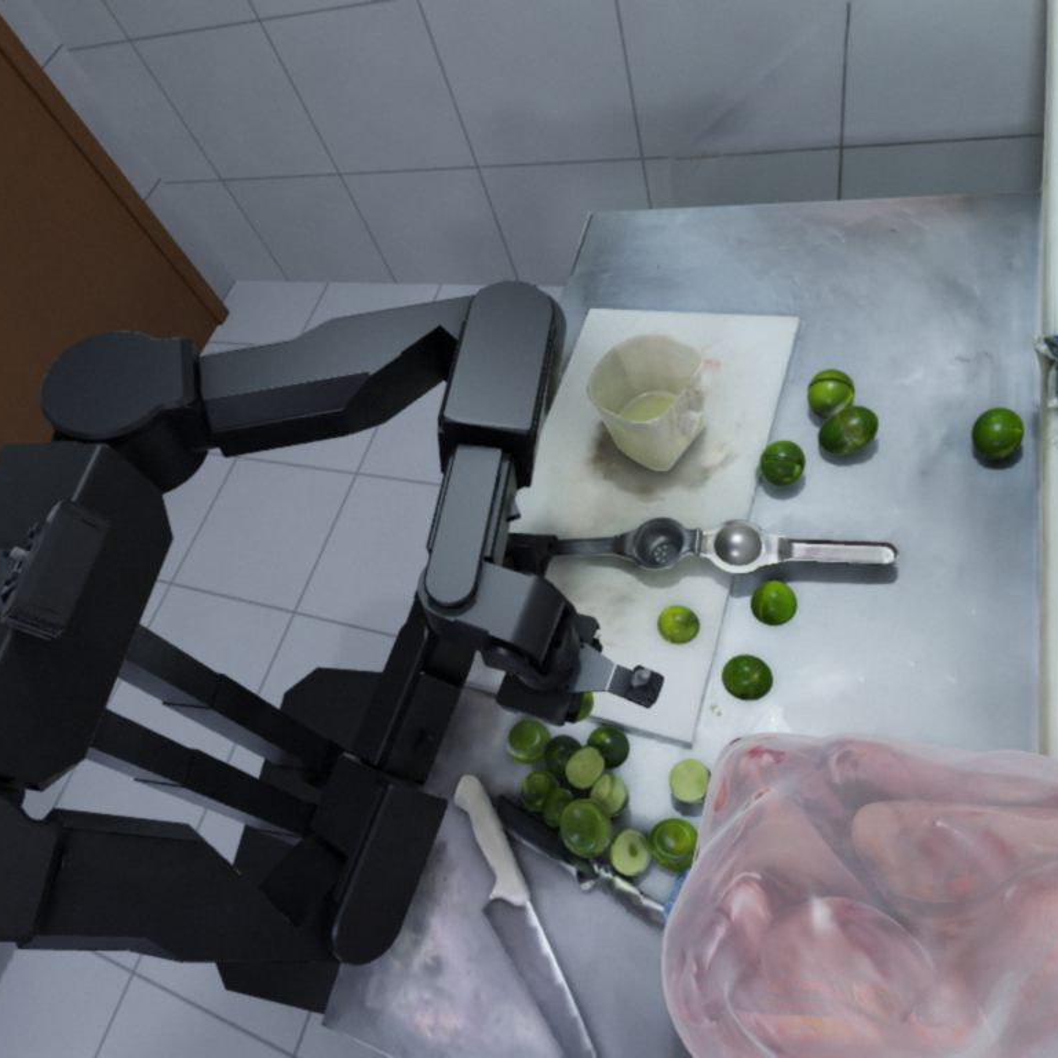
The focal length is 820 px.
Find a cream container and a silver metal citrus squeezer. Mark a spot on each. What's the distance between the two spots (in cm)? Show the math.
Cream container: at (660, 426), depth ≈ 93.2 cm
Silver metal citrus squeezer: at (743, 548), depth ≈ 88.8 cm
Gap across the image ≈ 15.9 cm
Depth gap = 93.2 − 88.8 = 4.4 cm
Distance = √(gap across the image² + depth gap²) = √(15.9² + 4.4²) = 16.5 cm
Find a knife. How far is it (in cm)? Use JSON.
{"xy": [564, 1015], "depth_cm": 76.4}
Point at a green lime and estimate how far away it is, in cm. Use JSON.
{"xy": [667, 843], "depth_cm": 80.1}
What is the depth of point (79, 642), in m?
0.652
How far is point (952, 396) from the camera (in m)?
0.961
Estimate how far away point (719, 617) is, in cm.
90.4
